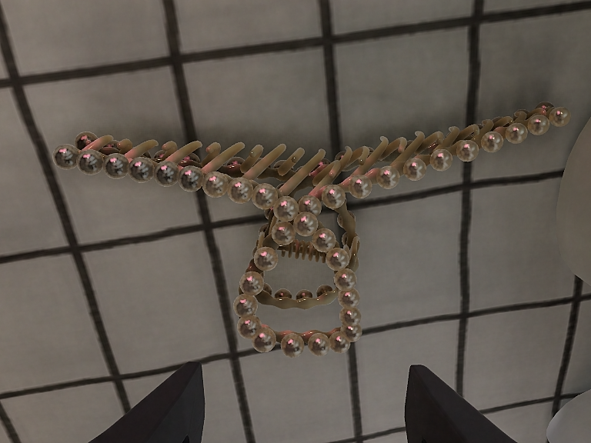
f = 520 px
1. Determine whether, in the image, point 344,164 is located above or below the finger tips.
Above.
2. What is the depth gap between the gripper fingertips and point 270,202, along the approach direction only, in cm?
~1.7 centimetres.
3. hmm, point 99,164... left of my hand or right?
Left.
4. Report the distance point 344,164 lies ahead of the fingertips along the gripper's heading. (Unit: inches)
~1.3 inches.
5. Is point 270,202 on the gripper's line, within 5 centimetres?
Yes.
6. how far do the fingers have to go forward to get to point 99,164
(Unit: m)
~0.023 metres.
